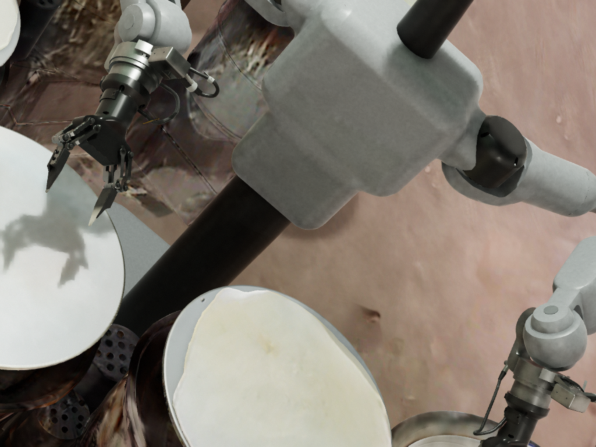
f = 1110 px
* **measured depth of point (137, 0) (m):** 1.5
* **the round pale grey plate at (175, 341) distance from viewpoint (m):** 1.6
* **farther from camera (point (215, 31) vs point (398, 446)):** point (215, 31)
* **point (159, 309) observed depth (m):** 2.1
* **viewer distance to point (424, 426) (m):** 2.0
